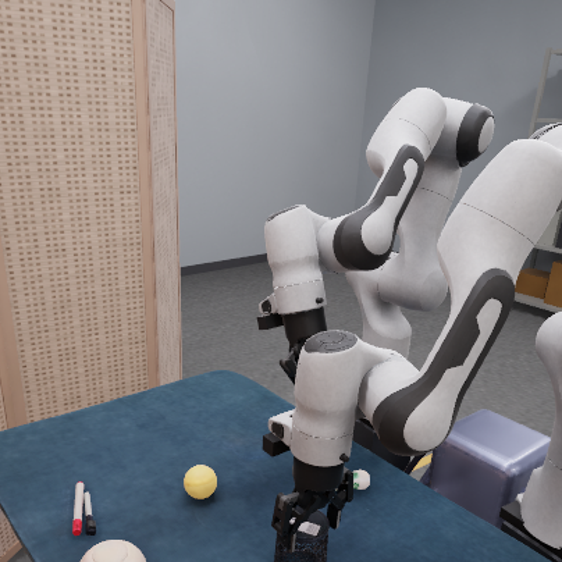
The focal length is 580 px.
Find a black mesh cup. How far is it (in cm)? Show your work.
Location: (305, 536)
Opposite edges: (275, 548), (326, 551)
Size in the image = sqrt((326 - 275)^2 + (551 - 548)^2) = 51 px
Real size ≈ 8.0 cm
Depth = focal length * real size / size in the image = 580 * 8.0 / 51 = 91.0 cm
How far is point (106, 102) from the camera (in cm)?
158.8
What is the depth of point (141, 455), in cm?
125.1
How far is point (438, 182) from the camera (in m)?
1.24
